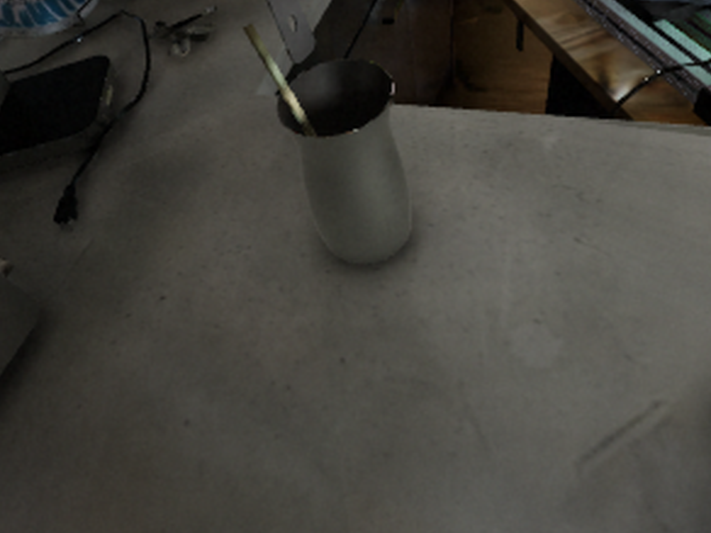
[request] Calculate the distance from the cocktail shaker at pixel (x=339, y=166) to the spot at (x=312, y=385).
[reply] 7 in
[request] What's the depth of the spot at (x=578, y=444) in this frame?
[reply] 15 in
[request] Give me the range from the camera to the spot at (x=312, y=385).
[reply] 17 in
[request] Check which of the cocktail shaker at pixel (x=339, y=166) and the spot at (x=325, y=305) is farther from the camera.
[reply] the spot at (x=325, y=305)
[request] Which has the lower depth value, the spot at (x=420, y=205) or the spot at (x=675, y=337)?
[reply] the spot at (x=675, y=337)
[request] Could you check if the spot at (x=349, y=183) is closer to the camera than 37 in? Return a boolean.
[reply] true
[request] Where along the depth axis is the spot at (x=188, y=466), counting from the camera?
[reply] 16 in
